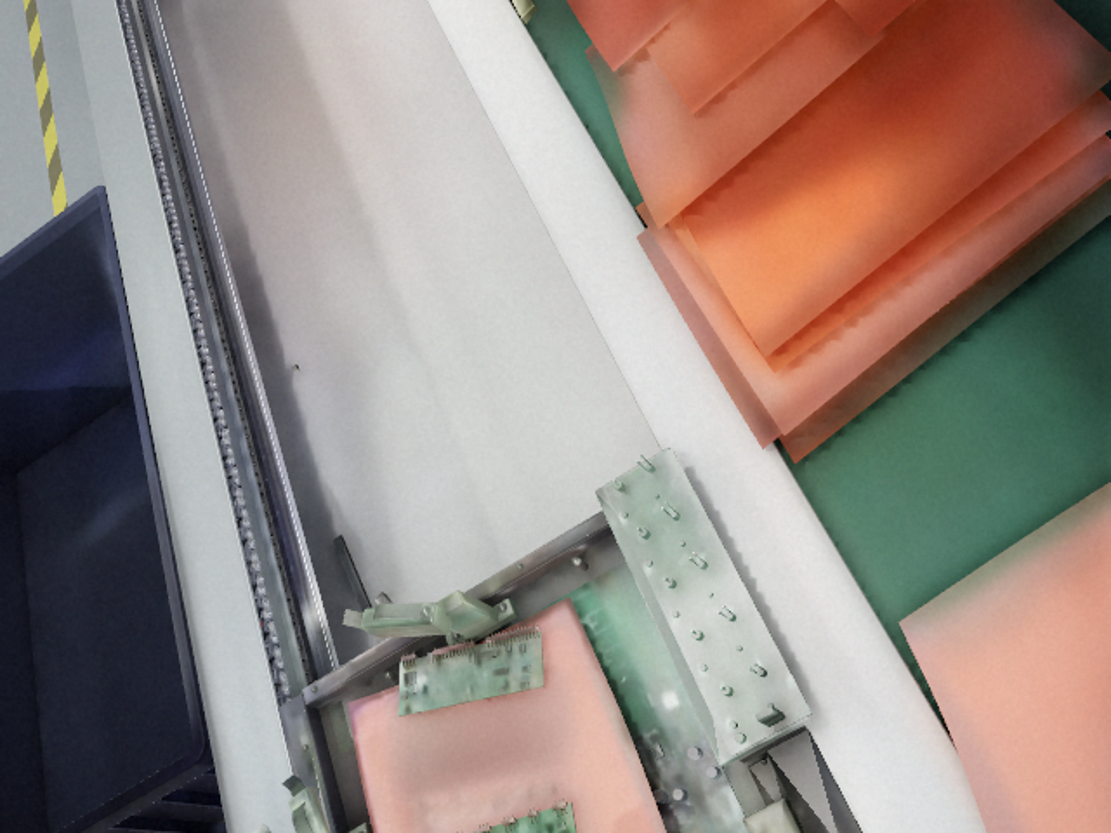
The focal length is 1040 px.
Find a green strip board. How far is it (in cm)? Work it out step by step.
Position in the image: (766, 686)
Edge pixels: (633, 472), (772, 735)
Span in the image = sqrt((772 - 633)**2 + (735 - 472)**2) = 297 px
True span ~ 16.2 cm
Depth = focal length * true span / span in the image = 1040 * 16.2 / 297 = 56.7 cm
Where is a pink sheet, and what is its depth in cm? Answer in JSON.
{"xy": [580, 750], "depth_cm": 56.6}
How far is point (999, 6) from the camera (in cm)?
56.3
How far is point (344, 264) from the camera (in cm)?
96.7
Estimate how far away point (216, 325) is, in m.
0.884
